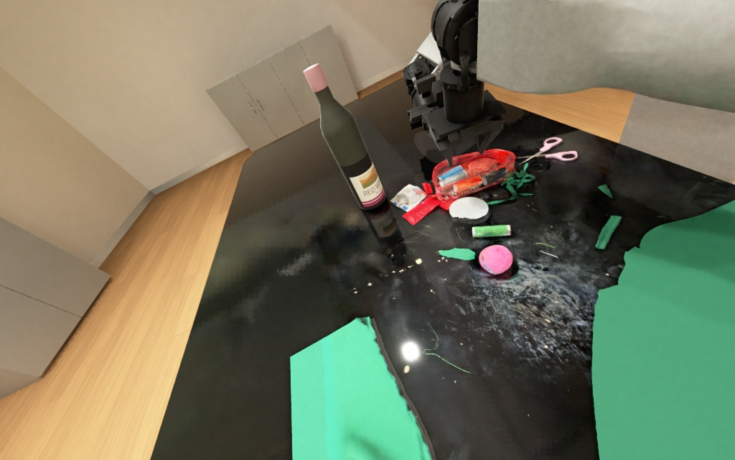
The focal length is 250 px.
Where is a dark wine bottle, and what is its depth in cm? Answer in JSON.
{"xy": [373, 195], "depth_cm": 55.7}
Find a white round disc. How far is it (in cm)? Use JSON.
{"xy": [469, 210], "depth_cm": 46.5}
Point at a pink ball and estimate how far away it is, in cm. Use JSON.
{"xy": [501, 257], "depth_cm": 35.1}
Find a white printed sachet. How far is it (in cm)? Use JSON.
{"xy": [415, 193], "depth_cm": 55.7}
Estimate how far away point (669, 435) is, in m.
0.214
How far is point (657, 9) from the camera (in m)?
0.175
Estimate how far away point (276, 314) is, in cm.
47.4
